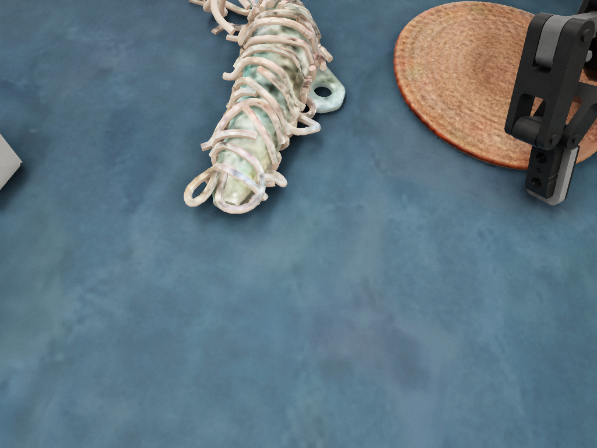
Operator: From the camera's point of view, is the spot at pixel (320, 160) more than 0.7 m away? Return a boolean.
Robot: False
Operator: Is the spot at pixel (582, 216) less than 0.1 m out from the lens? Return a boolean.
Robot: False
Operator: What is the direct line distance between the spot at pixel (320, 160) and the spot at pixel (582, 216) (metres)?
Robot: Approx. 0.160 m
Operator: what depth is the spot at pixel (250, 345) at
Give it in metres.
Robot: Approx. 0.215 m
